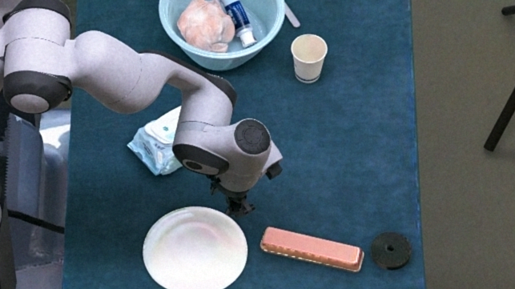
the white plate depth estimate: 4.5 meters
estimated depth of the paper cup at pixel [309, 53]: 4.8 meters
